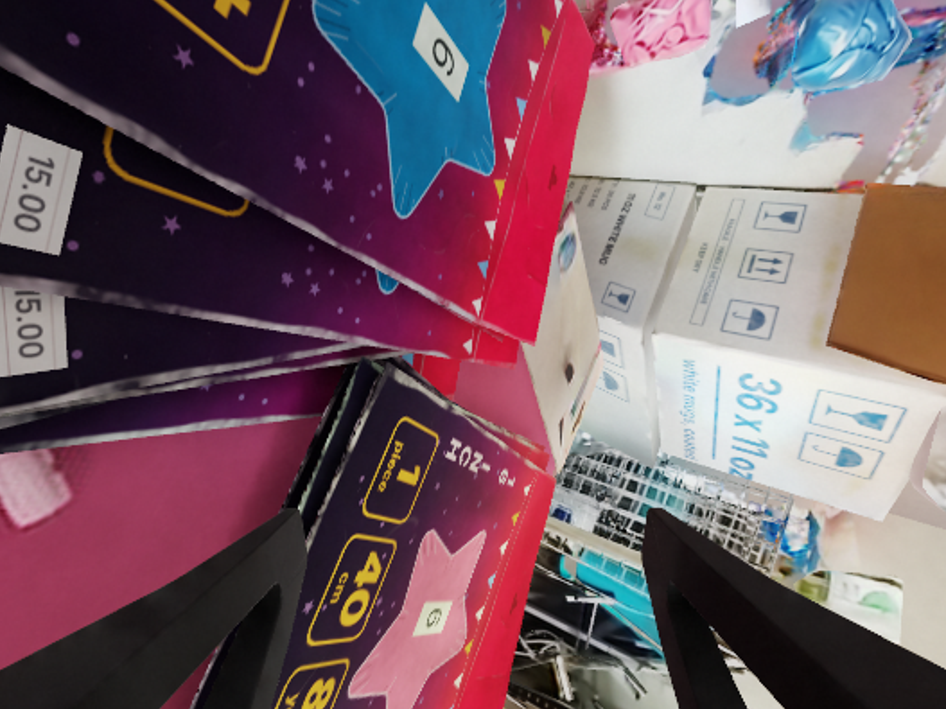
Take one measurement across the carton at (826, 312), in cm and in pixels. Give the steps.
Physical span: about 43.5 cm
Edge pixels: (771, 486), (867, 183)
Span in pixels = sqrt((867 - 771)^2 + (486 - 183)^2) = 318 px
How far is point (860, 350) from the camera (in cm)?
55.5
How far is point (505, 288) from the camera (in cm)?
25.8
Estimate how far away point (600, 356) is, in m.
0.512
